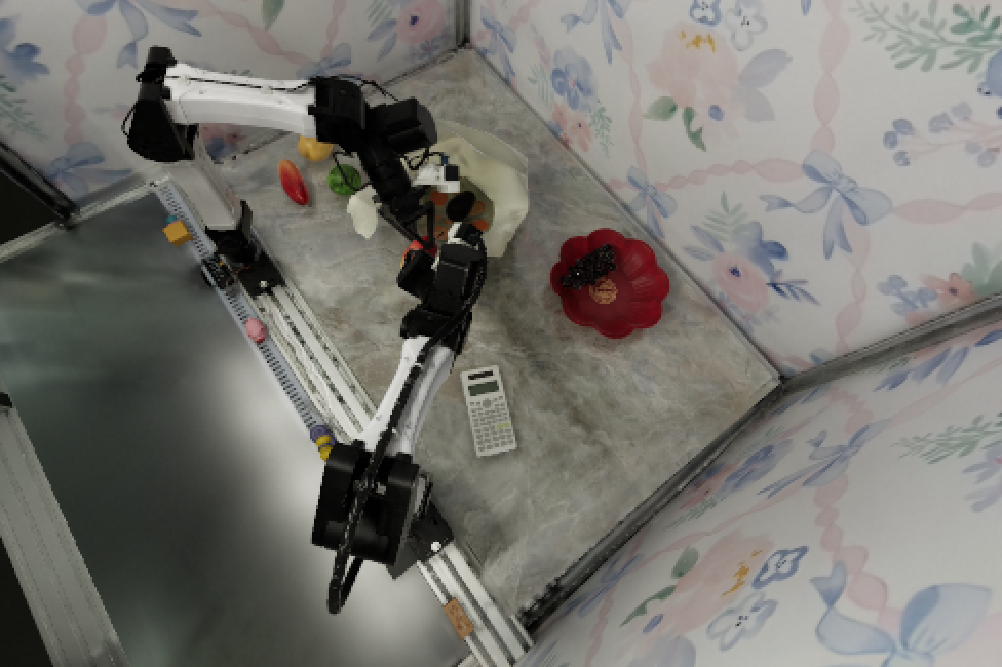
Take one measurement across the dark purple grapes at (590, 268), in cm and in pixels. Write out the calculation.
Real size ~ 13.7 cm
Opposite edges: (563, 287), (615, 252)
Apparent size = sqrt((615 - 563)**2 + (287 - 252)**2) = 63 px
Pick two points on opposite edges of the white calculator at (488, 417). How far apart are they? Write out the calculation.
Real size ~ 16.3 cm
Opposite edges: (478, 369), (497, 453)
Apparent size = sqrt((497 - 478)**2 + (453 - 369)**2) = 86 px
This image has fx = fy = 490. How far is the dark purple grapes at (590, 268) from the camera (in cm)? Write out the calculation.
Depth = focal length * real size / apparent size = 490 * 13.7 / 63 = 106.6 cm
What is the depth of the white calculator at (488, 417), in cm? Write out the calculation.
Depth = focal length * real size / apparent size = 490 * 16.3 / 86 = 92.9 cm
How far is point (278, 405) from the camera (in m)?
0.932
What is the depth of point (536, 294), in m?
1.067
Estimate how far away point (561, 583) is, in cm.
89.4
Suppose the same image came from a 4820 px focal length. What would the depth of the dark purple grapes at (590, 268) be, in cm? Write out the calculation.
Depth = focal length * real size / apparent size = 4820 * 13.7 / 63 = 1048.2 cm
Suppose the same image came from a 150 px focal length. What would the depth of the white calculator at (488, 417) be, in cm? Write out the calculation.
Depth = focal length * real size / apparent size = 150 * 16.3 / 86 = 28.4 cm
